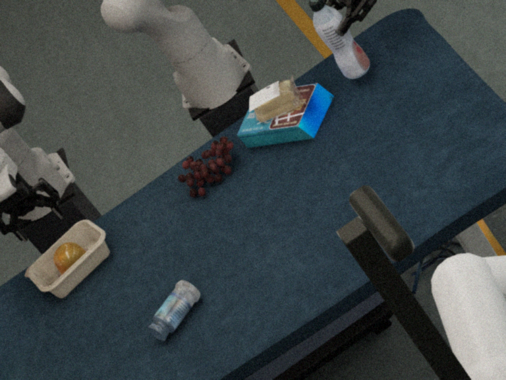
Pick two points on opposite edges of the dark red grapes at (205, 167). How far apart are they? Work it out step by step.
Physical size: about 13.2 cm
Endpoints: (186, 184), (233, 144)
Size in the image = sqrt((233 - 186)^2 + (184 - 144)^2) = 62 px
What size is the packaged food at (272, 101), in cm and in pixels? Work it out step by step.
Physical size: about 10.9 cm
Endpoints: (254, 110), (297, 89)
Size in the image = sqrt((297 - 254)^2 + (110 - 89)^2) = 48 px
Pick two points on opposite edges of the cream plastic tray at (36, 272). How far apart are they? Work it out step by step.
Physical size: about 18.8 cm
Endpoints: (39, 289), (102, 229)
Size in the image = sqrt((102 - 39)^2 + (289 - 229)^2) = 87 px
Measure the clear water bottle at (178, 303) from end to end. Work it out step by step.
Physical size: about 9.0 cm
Endpoints: (166, 320), (192, 285)
Size in the image = sqrt((192 - 166)^2 + (320 - 285)^2) = 44 px
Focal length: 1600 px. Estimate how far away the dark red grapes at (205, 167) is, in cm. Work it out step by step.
Depth = focal length * physical size / size in the image = 1600 * 13.2 / 62 = 340.6 cm
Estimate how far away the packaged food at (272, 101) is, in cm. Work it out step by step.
Depth = focal length * physical size / size in the image = 1600 * 10.9 / 48 = 363.3 cm
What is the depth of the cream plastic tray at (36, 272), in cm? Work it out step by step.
Depth = focal length * physical size / size in the image = 1600 * 18.8 / 87 = 345.7 cm
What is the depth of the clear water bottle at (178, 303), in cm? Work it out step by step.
Depth = focal length * physical size / size in the image = 1600 * 9.0 / 44 = 327.3 cm
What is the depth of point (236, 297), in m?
3.212
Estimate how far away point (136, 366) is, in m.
3.223
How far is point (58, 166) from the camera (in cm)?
381.6
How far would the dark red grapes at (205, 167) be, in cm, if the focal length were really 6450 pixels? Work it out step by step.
Depth = focal length * physical size / size in the image = 6450 * 13.2 / 62 = 1373.2 cm
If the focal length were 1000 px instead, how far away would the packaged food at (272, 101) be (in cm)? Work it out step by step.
Depth = focal length * physical size / size in the image = 1000 * 10.9 / 48 = 227.1 cm
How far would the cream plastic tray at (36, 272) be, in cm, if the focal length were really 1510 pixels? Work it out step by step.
Depth = focal length * physical size / size in the image = 1510 * 18.8 / 87 = 326.3 cm
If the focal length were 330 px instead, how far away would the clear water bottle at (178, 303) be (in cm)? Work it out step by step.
Depth = focal length * physical size / size in the image = 330 * 9.0 / 44 = 67.5 cm
